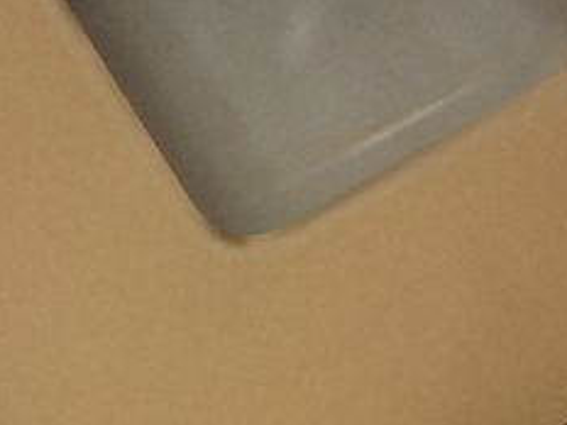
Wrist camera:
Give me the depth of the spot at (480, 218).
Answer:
4.0 inches.
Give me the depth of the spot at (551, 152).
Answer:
4.1 inches.
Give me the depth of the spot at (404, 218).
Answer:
4.0 inches.
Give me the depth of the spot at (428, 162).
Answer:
4.0 inches.
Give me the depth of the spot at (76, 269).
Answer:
3.9 inches.
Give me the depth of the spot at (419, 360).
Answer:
3.8 inches.
